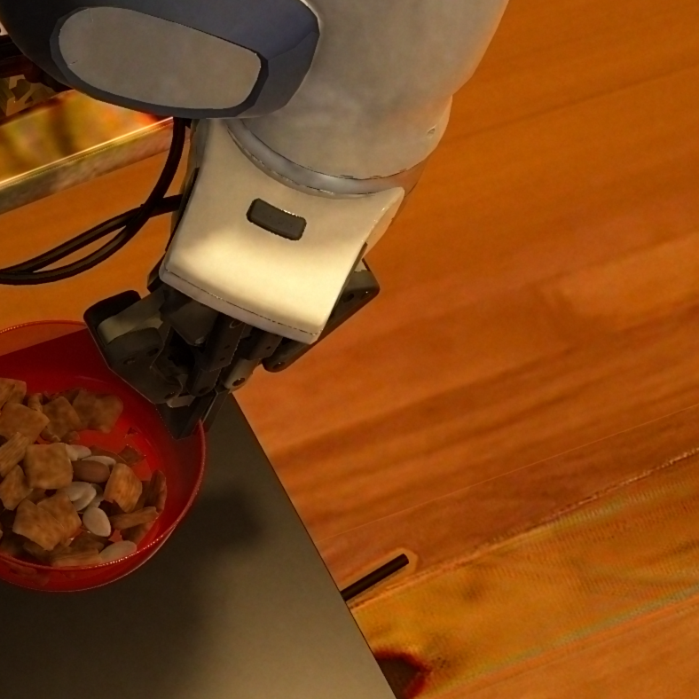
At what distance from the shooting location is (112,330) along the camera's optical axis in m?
1.178

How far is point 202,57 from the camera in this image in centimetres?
100.9

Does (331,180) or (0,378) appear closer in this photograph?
(331,180)

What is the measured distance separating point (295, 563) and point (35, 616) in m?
0.120

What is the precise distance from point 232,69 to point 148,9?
0.133 feet

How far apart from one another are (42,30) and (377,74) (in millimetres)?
116

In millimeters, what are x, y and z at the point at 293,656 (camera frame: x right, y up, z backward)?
(-25, -135, -1318)

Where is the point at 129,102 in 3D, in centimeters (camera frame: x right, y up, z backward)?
(-7.6, 8.5, -102.9)

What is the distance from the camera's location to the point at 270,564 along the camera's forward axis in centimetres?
134.0

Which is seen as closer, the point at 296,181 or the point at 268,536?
the point at 296,181

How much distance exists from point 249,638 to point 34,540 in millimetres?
134

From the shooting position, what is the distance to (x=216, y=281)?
1.068 m

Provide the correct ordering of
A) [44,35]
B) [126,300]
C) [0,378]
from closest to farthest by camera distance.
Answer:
1. [44,35]
2. [126,300]
3. [0,378]

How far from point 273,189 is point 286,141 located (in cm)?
2.1

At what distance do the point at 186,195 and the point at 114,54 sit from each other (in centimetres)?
9.5

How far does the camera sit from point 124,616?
1.315 meters

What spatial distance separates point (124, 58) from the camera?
1012 mm

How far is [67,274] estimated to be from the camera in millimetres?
1086

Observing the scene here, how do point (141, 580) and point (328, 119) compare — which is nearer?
point (328, 119)

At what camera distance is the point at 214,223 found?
1073mm

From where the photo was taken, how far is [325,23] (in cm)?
101.5

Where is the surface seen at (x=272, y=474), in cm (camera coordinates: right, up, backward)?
(-3.5, -5.7, -136.4)

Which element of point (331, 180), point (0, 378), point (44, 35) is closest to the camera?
point (44, 35)
